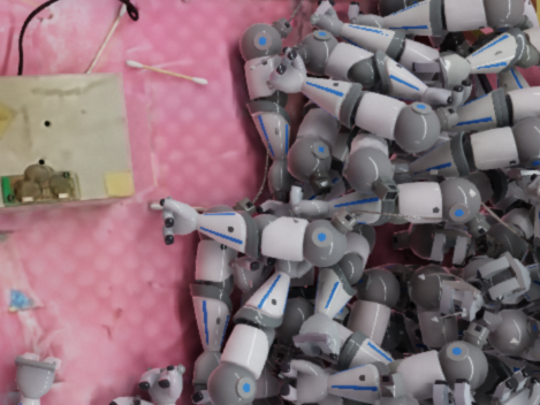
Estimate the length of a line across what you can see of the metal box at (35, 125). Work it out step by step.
Physical size ~ 9.5 cm
Edge pixels: (31, 75), (43, 209)
Size in pixels = sqrt((43 - 31)**2 + (209 - 75)**2) = 135 px
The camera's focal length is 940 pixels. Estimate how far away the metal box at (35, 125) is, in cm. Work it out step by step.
Depth = focal length * physical size / size in pixels = 940 * 9.5 / 135 = 66.1 cm
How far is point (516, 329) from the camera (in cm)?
67.0
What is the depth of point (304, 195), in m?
0.746
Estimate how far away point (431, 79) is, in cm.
77.8
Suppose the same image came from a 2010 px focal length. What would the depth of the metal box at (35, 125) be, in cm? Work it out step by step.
Depth = focal length * physical size / size in pixels = 2010 * 9.5 / 135 = 141.4 cm
